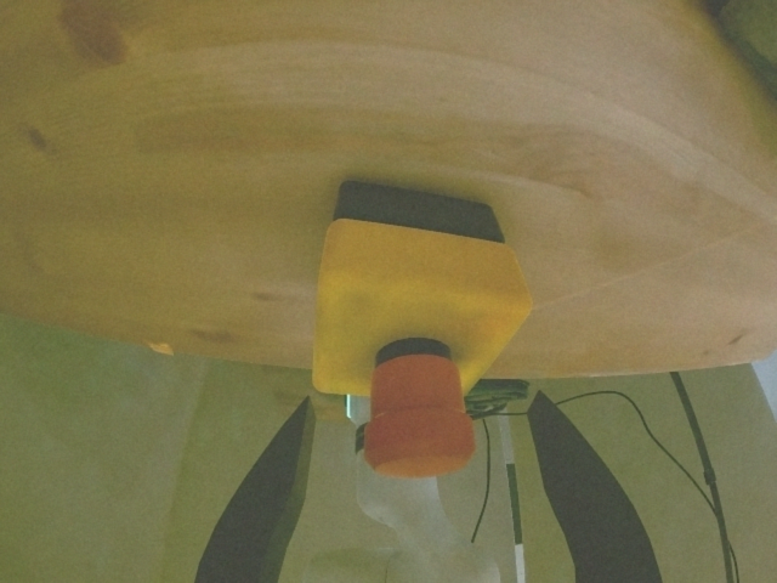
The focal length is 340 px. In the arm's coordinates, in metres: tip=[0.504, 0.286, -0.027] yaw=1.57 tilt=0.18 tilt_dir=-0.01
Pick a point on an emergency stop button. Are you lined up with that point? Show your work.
Emergency stop button: pixel (438, 269)
Spot straight below the gripper: (418, 376)
Offset right in the image ~ 0.005 m
Offset up in the image ~ 0.034 m
Image right, in the arm's axes = (cos(yaw), sin(yaw)) = (cos(1.57), sin(1.57)) = (0.001, 1.000)
Image up, in the arm's axes = (-sin(yaw), cos(yaw)) = (-1.000, 0.001)
Move = offset right * image right + offset up * image up = 0.005 * (0.001, 1.000) + 0.034 * (-1.000, 0.001) = (-0.034, 0.005) m
Target = tip + move = (0.504, 0.286) + (-0.034, 0.005) = (0.470, 0.291) m
Distance to move = sqrt((-0.034)**2 + 0.005**2) = 0.034 m
Lined up (within 0.02 m)? 0.034 >= 0.02, so no
